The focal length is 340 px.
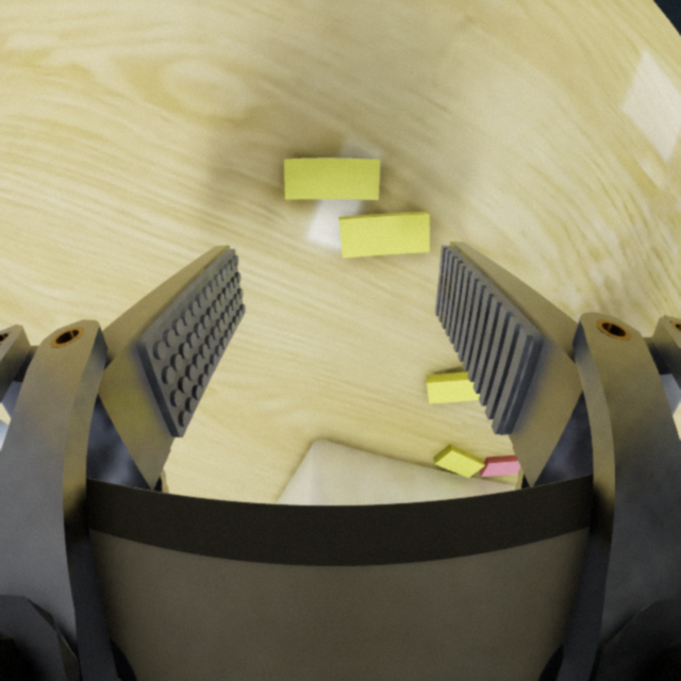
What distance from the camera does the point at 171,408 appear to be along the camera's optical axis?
0.183 feet

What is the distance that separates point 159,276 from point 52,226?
0.295 feet

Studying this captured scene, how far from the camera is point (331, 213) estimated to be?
6.49 inches

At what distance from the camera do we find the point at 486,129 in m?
0.139

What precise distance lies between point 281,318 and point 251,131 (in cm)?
10.5

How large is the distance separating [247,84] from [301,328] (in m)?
0.138

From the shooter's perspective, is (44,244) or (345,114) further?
(44,244)

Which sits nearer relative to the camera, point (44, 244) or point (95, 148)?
point (95, 148)

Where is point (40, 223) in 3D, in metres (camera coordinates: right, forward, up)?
(-0.198, 0.155, 0.077)

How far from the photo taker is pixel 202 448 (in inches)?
10.22

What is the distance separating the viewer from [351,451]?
0.821ft

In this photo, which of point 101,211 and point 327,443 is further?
point 327,443

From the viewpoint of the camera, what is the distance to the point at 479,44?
0.114 m

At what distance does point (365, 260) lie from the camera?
0.585 ft

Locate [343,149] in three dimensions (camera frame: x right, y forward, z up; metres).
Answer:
(0.001, 0.148, 0.092)

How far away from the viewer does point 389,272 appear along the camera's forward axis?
18.2 centimetres

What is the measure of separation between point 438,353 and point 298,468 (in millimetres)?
147
